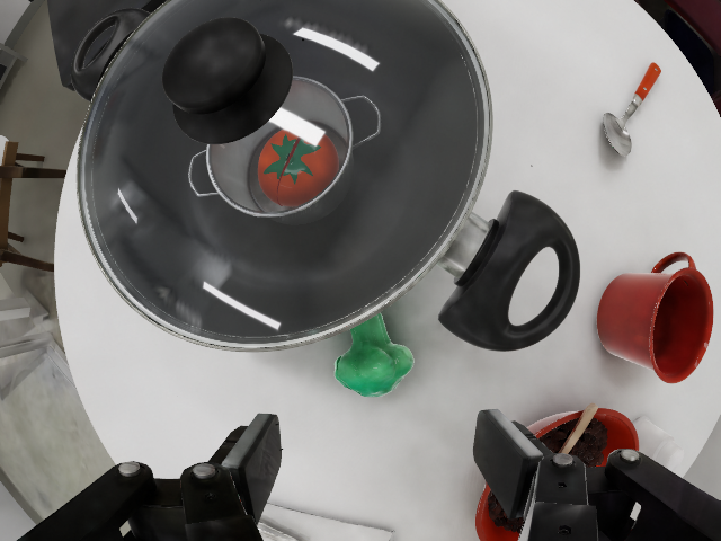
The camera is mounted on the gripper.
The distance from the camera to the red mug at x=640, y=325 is 0.186 m.
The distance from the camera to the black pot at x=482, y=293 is 0.151 m.
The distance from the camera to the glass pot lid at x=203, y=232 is 0.135 m.
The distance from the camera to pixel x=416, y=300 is 0.258 m.
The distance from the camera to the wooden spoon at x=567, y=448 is 0.210 m.
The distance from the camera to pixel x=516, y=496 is 0.069 m.
